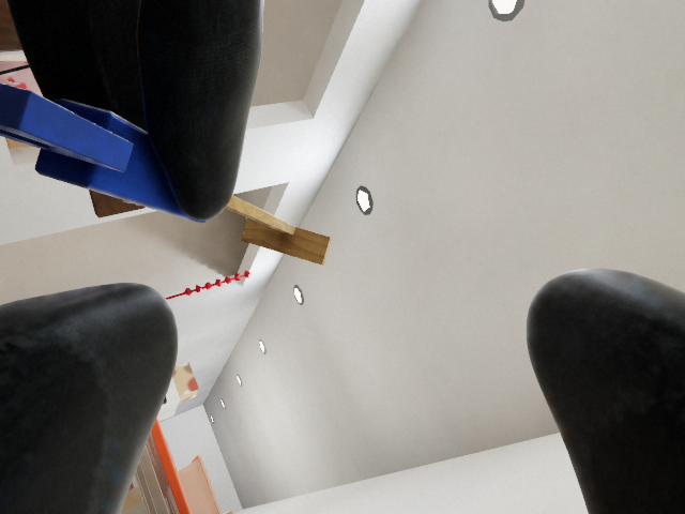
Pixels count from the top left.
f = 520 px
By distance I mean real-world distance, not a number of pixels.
How far does point (92, 462) sit from point (97, 99)? It's about 9.4 centimeters.
Camera distance of point (25, 9)? Close to 10.2 centimeters.
Tell me the distance from the viewpoint to point (97, 99). It's about 11.8 centimeters away.
depth check: point (563, 289) vs point (197, 504), which is farther My answer is point (197, 504).
How long would a straight line from point (197, 504) to point (25, 9) be? 198.4 centimeters
Point (155, 427) and point (92, 462): which of them is farther from the lens? Point (155, 427).
Point (130, 54) is how far from the camera? I'd say 12.3 centimeters.
